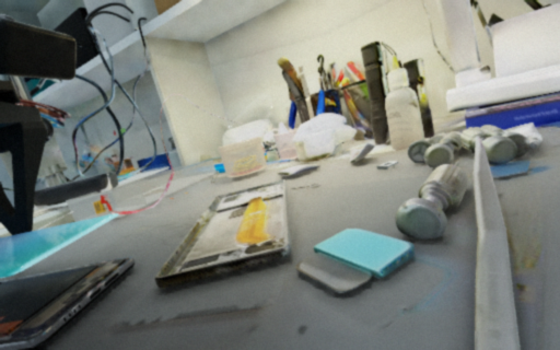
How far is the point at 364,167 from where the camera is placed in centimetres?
30.0

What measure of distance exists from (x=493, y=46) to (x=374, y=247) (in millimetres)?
368

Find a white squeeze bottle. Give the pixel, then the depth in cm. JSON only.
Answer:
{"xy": [406, 97], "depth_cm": 32.4}

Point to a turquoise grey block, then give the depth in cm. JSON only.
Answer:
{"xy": [347, 252], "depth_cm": 13.6}

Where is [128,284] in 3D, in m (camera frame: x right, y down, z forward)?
(-0.089, 0.065, 0.174)

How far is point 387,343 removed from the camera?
0.088 m

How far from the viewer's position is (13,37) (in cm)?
12.4

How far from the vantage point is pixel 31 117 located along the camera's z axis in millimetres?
203

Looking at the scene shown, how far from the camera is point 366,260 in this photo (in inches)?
4.91

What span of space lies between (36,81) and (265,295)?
40.98 inches

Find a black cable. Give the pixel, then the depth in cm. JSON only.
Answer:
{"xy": [91, 15], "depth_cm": 44.9}

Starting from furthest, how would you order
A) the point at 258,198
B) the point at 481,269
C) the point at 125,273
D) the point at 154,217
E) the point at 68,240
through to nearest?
the point at 154,217 > the point at 258,198 > the point at 125,273 > the point at 68,240 > the point at 481,269

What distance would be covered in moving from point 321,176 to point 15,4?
3.852 ft

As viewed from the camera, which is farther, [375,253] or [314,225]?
[314,225]

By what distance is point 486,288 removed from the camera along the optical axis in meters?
0.090

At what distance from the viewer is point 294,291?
0.412 feet

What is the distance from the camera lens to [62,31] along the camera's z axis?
0.704 metres

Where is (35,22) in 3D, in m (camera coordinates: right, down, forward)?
(-0.818, -0.511, 0.988)

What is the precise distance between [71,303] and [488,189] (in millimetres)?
209
